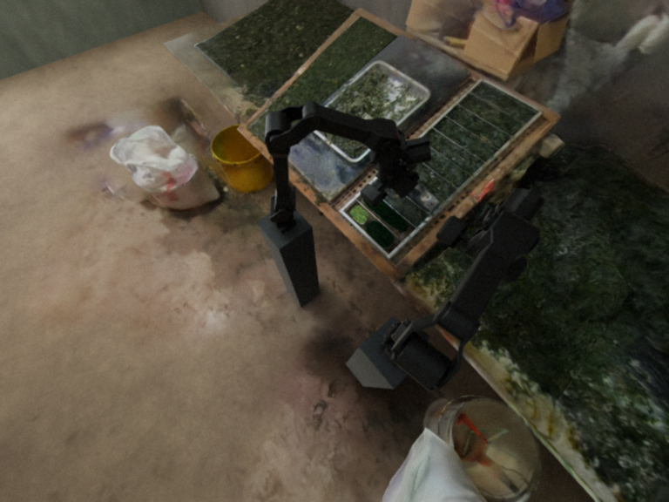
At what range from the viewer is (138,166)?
1509 millimetres

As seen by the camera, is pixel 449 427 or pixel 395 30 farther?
pixel 395 30

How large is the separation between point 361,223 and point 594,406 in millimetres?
804

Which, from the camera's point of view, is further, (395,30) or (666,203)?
(395,30)

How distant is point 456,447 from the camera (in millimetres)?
1288

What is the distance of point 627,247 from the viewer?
85.9 centimetres

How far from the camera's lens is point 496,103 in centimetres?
94.3

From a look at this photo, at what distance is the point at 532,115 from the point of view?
0.90 m

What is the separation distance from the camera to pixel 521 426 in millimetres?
1028

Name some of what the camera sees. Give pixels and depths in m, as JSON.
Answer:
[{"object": "seaweed sheet", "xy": [493, 119], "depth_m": 0.929}]

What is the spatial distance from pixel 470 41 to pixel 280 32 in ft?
3.44

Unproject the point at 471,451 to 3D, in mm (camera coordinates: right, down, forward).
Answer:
(647, 946, 1270)

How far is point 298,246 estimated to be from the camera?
3.214 ft

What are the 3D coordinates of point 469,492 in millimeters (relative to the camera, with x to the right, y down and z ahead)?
(398, 710, 791)

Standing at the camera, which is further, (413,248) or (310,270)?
(310,270)

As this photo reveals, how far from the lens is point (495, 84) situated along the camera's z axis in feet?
3.16

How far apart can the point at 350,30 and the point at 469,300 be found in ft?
4.36

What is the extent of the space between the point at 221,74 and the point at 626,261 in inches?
73.84
